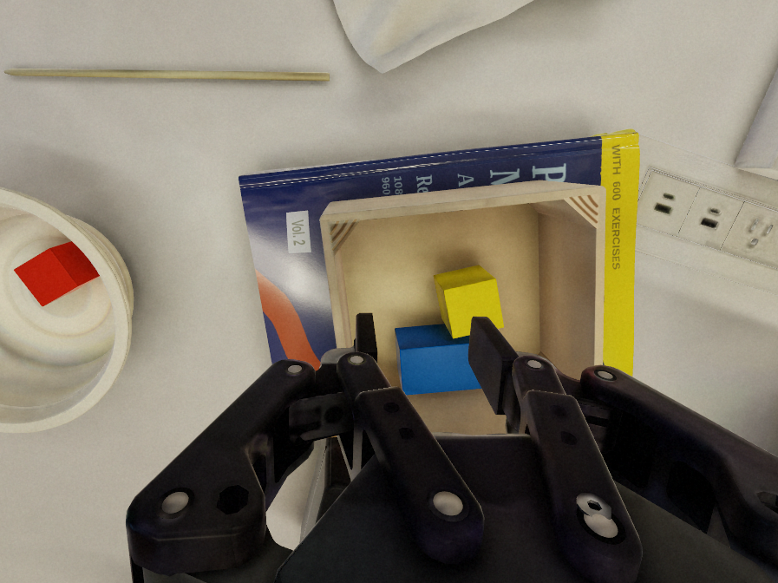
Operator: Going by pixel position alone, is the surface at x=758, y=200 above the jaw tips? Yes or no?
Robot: Yes.
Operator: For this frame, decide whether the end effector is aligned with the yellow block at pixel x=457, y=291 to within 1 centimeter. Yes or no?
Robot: No
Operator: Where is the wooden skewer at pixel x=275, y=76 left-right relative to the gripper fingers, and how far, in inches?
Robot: 3 inches left or so.
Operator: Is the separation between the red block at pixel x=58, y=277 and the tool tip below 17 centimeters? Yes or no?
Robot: No
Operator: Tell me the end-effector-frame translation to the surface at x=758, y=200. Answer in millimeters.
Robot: Using the gripper's own axes, the move from the fingertips to the surface at x=758, y=200 is 269 millimeters right, 43 millimeters up and 126 millimeters forward.
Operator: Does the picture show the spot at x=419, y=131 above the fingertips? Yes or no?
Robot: Yes.
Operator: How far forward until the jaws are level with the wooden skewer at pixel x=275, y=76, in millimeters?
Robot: About 120 millimeters, forward only.
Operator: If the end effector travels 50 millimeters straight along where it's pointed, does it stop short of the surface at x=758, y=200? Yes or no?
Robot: Yes
